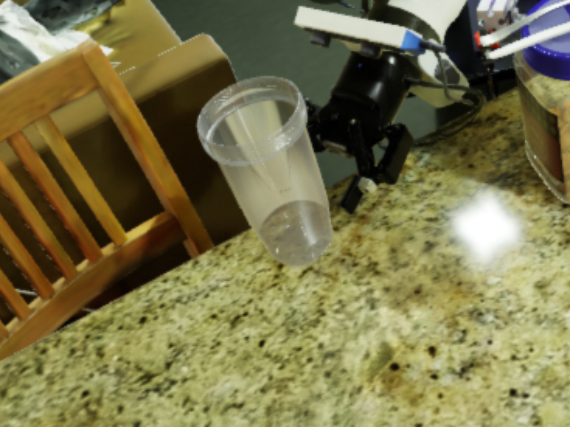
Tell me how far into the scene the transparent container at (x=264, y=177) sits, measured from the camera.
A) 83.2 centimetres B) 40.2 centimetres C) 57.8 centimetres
A
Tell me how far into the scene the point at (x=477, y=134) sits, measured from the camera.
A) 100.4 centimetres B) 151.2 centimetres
A
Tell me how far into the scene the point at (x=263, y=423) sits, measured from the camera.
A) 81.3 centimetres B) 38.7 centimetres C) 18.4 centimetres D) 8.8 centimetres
A
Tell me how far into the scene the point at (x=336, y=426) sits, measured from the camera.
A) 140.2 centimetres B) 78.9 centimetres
B
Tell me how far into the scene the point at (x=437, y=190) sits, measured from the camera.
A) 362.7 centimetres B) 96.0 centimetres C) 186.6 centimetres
B
